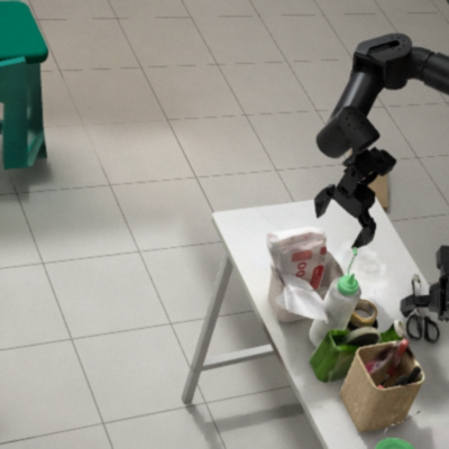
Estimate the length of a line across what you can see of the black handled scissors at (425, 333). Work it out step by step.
Physical size ~ 9.2 cm
Opposite edges: (410, 316), (435, 343)
Size in pixels = sqrt((435 - 410)**2 + (343 - 316)**2) = 37 px
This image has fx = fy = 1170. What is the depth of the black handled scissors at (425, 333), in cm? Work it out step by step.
Depth = focal length * physical size / size in pixels = 1170 * 9.2 / 37 = 290.9 cm
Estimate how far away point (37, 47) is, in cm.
355.2
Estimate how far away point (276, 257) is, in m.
2.584
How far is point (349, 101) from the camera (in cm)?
262.7
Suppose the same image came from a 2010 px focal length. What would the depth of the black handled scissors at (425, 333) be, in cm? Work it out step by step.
Depth = focal length * physical size / size in pixels = 2010 * 9.2 / 37 = 499.8 cm
